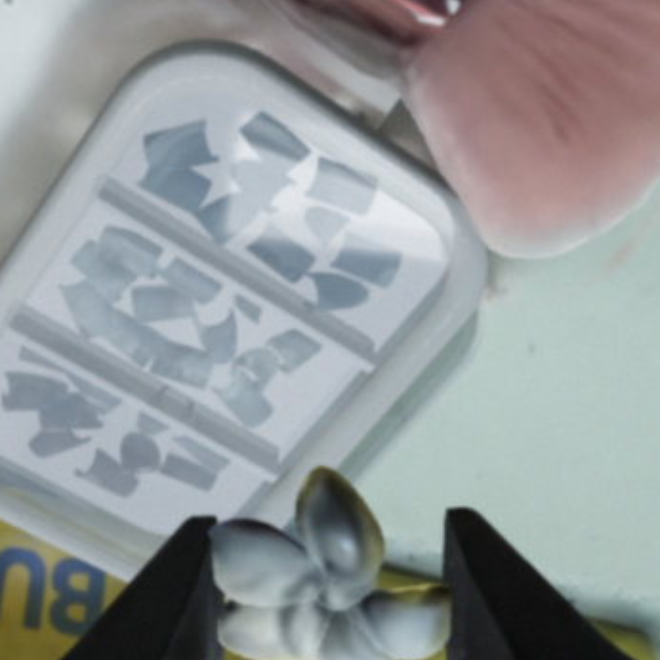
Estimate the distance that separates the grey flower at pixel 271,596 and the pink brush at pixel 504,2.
85 mm
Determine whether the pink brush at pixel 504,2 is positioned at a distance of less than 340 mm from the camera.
yes
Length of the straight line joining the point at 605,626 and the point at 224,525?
178 mm
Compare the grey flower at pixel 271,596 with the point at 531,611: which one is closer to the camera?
the point at 531,611
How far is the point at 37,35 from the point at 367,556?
110 mm
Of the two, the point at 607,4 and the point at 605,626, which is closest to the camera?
the point at 607,4
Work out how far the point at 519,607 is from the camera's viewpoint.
87 mm
